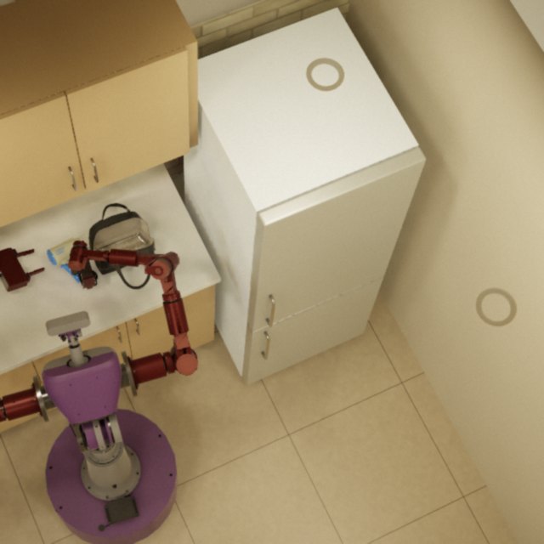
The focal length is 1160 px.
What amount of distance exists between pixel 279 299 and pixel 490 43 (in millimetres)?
1407

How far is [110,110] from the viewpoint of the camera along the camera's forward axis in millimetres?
3688

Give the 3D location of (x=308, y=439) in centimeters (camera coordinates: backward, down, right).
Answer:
(-535.9, 77.8, 16.7)

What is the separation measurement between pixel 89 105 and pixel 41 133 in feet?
0.574

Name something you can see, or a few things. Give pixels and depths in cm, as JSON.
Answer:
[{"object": "hanging cupboard", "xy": [147, 119], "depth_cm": 384.0}, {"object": "freezer", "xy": [307, 340], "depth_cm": 519.4}, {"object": "cooler", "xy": [287, 278], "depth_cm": 436.6}]

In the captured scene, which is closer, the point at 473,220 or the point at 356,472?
the point at 473,220

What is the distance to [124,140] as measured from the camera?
3.895 m

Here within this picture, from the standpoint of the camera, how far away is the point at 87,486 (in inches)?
192.97

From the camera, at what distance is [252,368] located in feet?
17.026

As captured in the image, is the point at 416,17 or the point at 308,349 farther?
the point at 308,349

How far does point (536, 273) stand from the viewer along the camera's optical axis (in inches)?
154.95

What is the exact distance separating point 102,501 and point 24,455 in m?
0.569

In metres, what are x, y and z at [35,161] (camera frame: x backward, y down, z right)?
(-3.752, -0.357, -0.768)

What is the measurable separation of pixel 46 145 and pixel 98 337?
1211 millimetres

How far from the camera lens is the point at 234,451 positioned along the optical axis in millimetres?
5318

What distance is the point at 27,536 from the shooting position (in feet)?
16.794

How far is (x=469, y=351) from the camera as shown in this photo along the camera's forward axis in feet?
15.867
